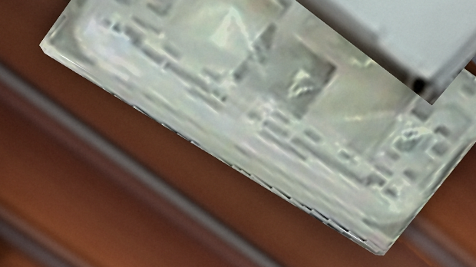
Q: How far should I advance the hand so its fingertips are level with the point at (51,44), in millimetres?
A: 77 millimetres
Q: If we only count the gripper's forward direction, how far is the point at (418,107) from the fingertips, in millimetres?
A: 73 millimetres
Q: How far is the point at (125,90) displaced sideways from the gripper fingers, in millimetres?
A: left: 35 millimetres
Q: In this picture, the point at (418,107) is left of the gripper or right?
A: right
